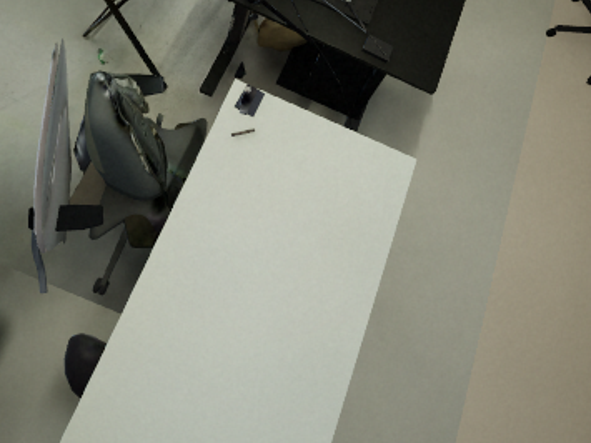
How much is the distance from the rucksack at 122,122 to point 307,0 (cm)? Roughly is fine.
96 centimetres
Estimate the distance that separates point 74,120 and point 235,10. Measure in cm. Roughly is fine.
91 centimetres
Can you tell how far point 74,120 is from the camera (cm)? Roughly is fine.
290 centimetres
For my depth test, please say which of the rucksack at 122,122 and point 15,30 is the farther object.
Point 15,30
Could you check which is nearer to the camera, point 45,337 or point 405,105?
Point 45,337
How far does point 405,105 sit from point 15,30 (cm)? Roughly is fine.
199 centimetres
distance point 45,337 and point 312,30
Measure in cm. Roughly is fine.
164 centimetres
